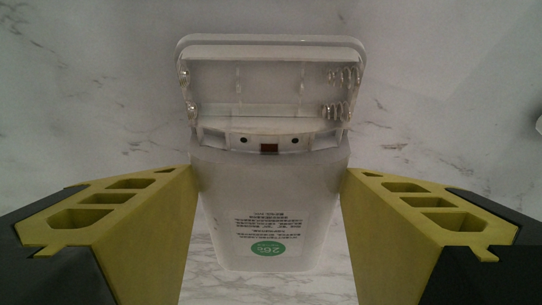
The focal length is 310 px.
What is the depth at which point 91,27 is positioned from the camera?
13.0 centimetres

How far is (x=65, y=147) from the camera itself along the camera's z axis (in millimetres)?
179

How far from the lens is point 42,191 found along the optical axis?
208mm

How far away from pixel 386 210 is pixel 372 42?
0.091 meters

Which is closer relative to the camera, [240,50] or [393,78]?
[240,50]

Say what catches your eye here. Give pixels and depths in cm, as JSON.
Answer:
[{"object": "white remote control", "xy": [246, 154], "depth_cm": 10.1}]

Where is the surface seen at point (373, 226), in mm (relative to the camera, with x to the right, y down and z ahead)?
(27, 20, 81)

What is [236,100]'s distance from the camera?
0.096 m

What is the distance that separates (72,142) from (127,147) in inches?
1.19

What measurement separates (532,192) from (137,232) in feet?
0.846

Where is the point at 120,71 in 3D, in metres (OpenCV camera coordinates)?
(-0.070, -0.038, 0.145)

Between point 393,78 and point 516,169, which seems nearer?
point 393,78

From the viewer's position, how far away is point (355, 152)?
18.5 cm

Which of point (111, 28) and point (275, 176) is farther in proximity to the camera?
point (111, 28)

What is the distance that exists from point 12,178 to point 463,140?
0.913ft

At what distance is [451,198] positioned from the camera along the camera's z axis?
2.96 inches

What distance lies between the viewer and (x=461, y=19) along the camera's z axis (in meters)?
0.129

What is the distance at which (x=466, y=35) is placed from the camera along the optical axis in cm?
13.4
